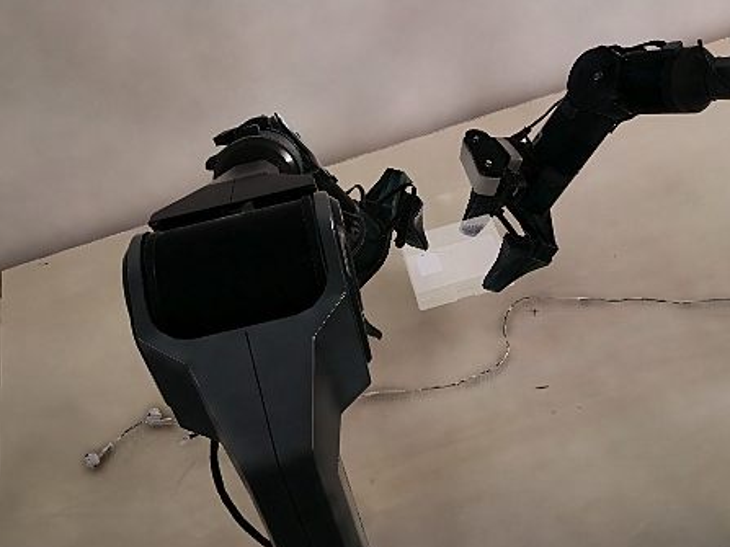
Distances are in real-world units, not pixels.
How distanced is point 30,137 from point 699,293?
32.12 inches

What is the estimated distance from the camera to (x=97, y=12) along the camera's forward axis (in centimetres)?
89.6

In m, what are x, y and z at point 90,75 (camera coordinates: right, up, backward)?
(-0.330, 0.238, -0.941)

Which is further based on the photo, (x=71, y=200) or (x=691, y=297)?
(x=71, y=200)

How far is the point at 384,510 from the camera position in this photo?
0.736 metres

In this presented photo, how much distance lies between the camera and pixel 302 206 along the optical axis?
337 mm

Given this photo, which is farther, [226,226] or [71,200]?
[71,200]

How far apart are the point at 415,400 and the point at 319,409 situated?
50.6 cm

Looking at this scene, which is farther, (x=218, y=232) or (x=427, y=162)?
(x=427, y=162)

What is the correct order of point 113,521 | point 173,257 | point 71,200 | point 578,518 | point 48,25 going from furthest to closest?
point 71,200 → point 48,25 → point 113,521 → point 578,518 → point 173,257

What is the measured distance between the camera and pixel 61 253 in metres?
1.082

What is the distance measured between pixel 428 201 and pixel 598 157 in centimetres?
24.0

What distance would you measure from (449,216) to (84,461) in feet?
1.738

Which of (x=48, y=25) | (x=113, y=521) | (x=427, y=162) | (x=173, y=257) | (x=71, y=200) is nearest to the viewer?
(x=173, y=257)

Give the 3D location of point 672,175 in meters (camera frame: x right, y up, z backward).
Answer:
(0.398, 0.127, -1.012)

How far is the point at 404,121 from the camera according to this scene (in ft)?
3.705

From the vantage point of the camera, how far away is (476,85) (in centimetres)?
112.9

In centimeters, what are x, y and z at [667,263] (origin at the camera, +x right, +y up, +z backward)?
(35.1, 1.1, -90.5)

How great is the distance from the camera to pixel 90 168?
1.020 metres

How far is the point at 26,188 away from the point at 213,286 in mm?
788

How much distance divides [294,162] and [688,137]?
0.751 meters

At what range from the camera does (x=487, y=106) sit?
116.0cm

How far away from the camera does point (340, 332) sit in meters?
0.326
